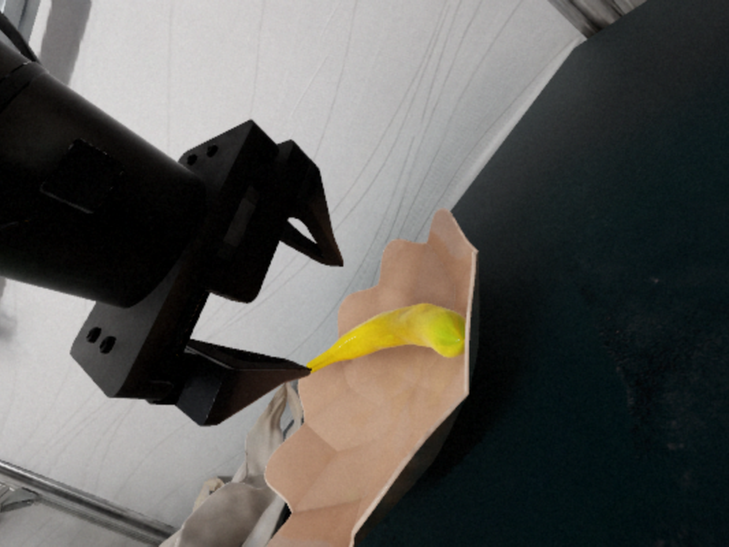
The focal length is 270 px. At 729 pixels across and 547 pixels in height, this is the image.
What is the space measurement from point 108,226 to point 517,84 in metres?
0.479

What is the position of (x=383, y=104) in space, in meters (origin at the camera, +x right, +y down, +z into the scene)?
(0.025, -0.234, 0.381)

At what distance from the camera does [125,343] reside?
0.082 metres

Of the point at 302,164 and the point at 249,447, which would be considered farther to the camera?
the point at 249,447

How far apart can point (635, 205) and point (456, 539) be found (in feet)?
0.654

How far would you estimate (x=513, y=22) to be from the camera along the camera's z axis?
360 mm

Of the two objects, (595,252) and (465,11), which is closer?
(595,252)

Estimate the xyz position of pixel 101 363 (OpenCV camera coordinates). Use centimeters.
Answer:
(-8.4, 2.9, 8.5)

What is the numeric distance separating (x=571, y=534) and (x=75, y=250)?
18.6 centimetres

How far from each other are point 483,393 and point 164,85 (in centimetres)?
51.1

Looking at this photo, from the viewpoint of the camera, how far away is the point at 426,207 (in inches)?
16.71

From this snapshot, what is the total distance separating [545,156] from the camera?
0.875 ft

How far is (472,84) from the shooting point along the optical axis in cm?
37.7

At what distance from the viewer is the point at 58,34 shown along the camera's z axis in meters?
0.337

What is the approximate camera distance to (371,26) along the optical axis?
13.93 inches

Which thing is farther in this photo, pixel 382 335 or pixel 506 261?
pixel 382 335

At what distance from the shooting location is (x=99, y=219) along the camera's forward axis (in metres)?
0.070
